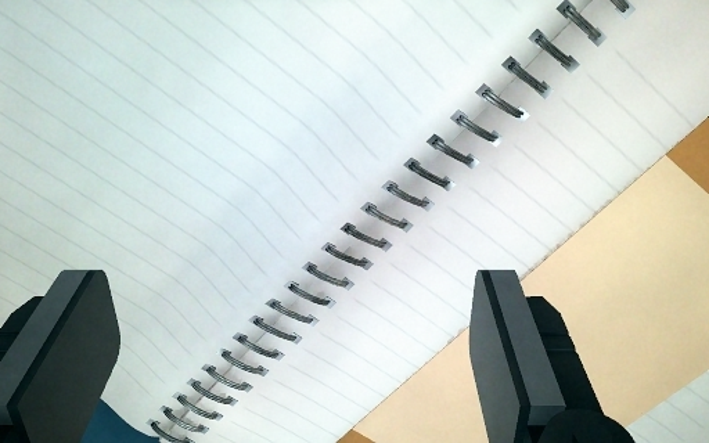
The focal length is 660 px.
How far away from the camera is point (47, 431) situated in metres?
0.105

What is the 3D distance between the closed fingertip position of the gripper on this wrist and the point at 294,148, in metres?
0.055

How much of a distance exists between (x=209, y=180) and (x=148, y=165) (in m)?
0.017

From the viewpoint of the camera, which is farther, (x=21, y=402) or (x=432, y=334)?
(x=432, y=334)

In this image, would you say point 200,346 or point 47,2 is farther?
point 200,346

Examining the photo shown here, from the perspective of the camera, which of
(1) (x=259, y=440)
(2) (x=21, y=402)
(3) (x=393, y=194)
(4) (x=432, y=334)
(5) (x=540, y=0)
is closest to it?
(2) (x=21, y=402)

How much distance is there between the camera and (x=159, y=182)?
18.2 centimetres

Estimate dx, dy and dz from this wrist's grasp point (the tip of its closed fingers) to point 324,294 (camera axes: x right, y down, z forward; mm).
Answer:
(4, 5, 59)

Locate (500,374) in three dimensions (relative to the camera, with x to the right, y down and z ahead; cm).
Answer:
(2.4, 2.5, 10.8)

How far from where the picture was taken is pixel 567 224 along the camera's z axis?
0.181 metres

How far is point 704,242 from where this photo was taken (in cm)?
18.2

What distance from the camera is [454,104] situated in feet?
0.521

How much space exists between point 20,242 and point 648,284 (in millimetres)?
181

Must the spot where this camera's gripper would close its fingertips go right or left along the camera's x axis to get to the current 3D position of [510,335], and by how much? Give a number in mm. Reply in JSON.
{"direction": "right", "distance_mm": 38}

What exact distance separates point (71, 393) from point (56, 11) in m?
0.095

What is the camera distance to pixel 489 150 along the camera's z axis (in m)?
0.170

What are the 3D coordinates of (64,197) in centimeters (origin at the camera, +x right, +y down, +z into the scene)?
(-8.1, -0.7, 18.4)

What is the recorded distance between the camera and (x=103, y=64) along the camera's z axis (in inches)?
6.51

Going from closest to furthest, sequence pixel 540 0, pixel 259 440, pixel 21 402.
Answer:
pixel 21 402 < pixel 540 0 < pixel 259 440

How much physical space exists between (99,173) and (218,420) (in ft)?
0.295

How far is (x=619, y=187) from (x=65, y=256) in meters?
0.157

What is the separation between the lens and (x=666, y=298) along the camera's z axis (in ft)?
0.627

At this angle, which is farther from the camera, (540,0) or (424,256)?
(424,256)

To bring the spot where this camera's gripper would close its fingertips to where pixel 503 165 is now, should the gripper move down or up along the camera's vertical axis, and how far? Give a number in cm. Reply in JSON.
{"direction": "up", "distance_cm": 3.1}

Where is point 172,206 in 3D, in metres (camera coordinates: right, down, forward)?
(-0.051, -0.004, 0.186)

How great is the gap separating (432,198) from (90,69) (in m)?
0.093

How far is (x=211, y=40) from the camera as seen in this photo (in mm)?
162
